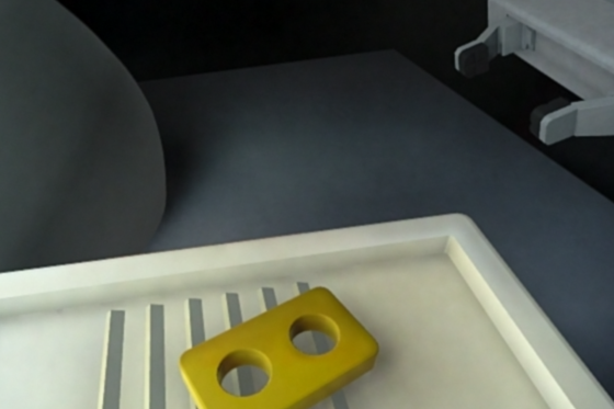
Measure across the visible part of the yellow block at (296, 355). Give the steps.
True size ≈ 4.4 cm
Edge pixels: (198, 408), (359, 323)
Apparent size = sqrt((359 - 198)^2 + (408 - 323)^2) = 182 px
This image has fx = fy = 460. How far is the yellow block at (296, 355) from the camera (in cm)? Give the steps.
Distance = focal length * true size / apparent size = 460 * 4.4 / 182 = 11.1 cm
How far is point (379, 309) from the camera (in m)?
0.142
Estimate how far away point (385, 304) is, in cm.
14.3
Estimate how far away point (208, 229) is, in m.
0.409
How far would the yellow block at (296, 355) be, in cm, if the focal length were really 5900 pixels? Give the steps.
Distance = focal length * true size / apparent size = 5900 * 4.4 / 182 = 142.6 cm
